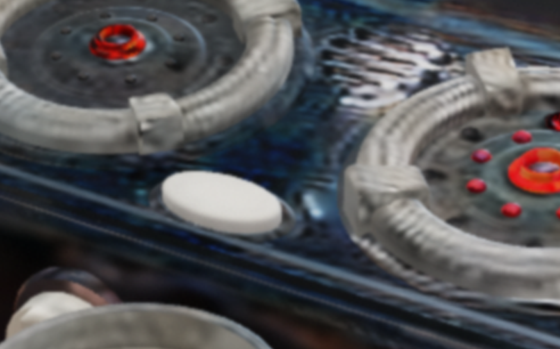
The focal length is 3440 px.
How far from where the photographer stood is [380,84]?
2.617 feet

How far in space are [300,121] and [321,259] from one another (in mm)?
54

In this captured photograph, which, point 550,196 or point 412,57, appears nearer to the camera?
point 550,196

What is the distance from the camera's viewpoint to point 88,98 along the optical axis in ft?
2.599

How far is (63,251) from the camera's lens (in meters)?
0.750

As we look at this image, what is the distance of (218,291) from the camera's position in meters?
0.733

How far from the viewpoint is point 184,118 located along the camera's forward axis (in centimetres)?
77.5

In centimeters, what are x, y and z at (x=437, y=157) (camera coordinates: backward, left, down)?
(-76.9, -3.5, -0.4)

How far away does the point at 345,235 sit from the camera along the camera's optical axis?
747 millimetres

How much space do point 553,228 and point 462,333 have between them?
0.043 meters

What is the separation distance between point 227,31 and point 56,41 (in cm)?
4.1

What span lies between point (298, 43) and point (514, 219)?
8.9cm

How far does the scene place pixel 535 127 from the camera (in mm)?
778

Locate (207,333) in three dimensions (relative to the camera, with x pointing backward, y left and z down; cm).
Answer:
(-69.6, 1.5, 3.2)

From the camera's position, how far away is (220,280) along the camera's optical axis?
734mm
